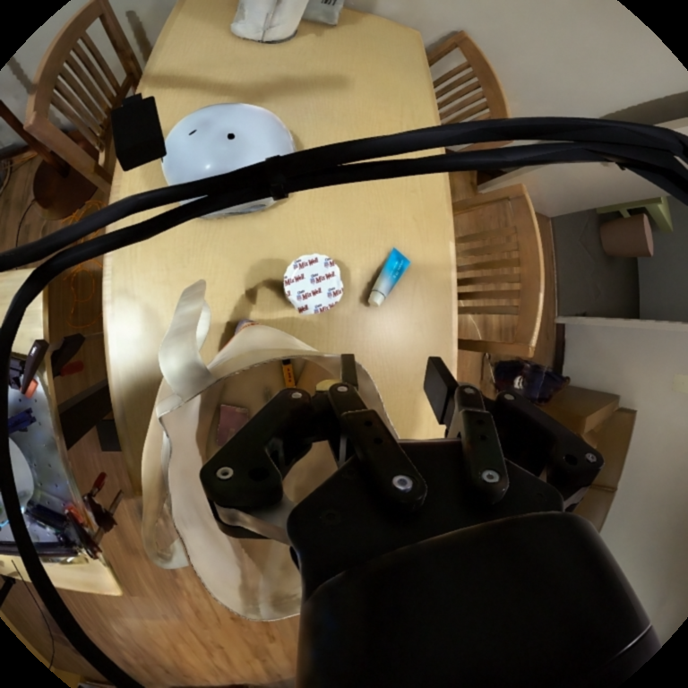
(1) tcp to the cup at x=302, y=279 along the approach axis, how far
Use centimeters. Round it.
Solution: 32 centimeters or so.
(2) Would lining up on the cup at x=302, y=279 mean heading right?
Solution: nope
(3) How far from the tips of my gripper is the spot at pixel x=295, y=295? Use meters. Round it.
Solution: Distance is 0.32 meters.
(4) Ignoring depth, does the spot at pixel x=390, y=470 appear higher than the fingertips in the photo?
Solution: Nope.
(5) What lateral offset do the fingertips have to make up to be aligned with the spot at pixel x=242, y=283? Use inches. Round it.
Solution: Something like 8 inches left.
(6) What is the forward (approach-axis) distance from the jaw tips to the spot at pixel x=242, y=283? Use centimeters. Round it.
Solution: It's 36 centimeters.
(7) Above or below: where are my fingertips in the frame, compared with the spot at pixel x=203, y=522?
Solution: The fingertips appear above the spot at pixel x=203, y=522 in the frame.
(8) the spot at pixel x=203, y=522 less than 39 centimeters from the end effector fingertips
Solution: yep
